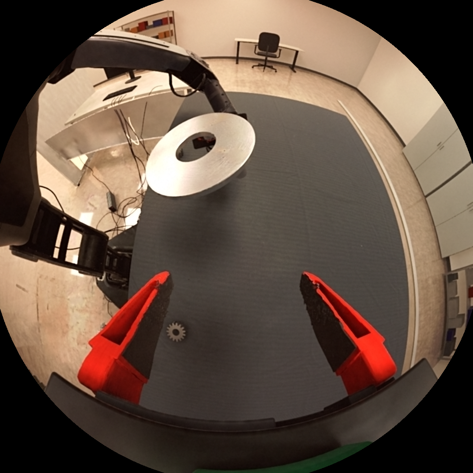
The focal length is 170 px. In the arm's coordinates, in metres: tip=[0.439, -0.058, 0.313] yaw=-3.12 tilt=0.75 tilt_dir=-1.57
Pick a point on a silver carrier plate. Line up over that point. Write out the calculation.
Silver carrier plate: at (232, 140)
Going straight down, the gripper lands at: (229, 287)
Error right in the image ~ -0.004 m
Error up in the image ~ 0.139 m
Image right, in the arm's axes = (cos(yaw), sin(yaw)) = (cos(-3.12), sin(-3.12)) = (-1.000, -0.022)
Image up, in the arm's axes = (-sin(yaw), cos(yaw)) = (0.022, -1.000)
Move = error right * image right + error up * image up = -0.004 * (-1.000, -0.022) + 0.139 * (0.022, -1.000) = (0.007, -0.139) m
Target = tip + move = (0.439, -0.058) + (0.007, -0.139) = (0.446, -0.197) m
Length of the move = sqrt(0.007**2 + (-0.139)**2) = 0.139 m
Lined up before the move (within 0.02 m)? 0.139 >= 0.02, so no
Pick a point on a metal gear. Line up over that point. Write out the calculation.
Metal gear: at (178, 337)
Going straight down, the gripper lands at: (229, 287)
Error right in the image ~ -0.108 m
Error up in the image ~ -0.115 m
Image right, in the arm's axes = (cos(yaw), sin(yaw)) = (cos(-3.12), sin(-3.12)) = (-1.000, -0.022)
Image up, in the arm's axes = (-sin(yaw), cos(yaw)) = (0.022, -1.000)
Move = error right * image right + error up * image up = -0.108 * (-1.000, -0.022) + (-0.115) * (0.022, -1.000) = (0.105, 0.117) m
Target = tip + move = (0.439, -0.058) + (0.105, 0.117) = (0.544, 0.059) m
Length of the move = sqrt(0.105**2 + 0.117**2) = 0.157 m
Lined up before the move (within 0.02 m)? 0.157 >= 0.02, so no
